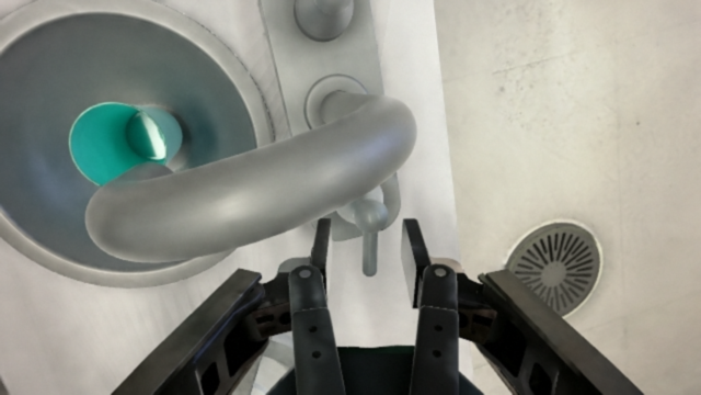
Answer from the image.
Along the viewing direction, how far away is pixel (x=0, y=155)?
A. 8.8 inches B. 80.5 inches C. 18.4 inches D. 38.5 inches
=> A. 8.8 inches
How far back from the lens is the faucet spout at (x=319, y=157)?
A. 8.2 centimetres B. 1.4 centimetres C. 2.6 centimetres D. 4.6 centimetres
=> A. 8.2 centimetres
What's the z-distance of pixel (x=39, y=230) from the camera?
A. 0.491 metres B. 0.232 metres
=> B. 0.232 metres
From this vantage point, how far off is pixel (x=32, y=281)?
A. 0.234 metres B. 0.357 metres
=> A. 0.234 metres
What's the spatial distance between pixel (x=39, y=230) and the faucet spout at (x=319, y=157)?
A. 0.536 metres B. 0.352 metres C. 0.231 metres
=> C. 0.231 metres
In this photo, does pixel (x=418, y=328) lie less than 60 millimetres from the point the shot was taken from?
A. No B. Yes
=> A. No
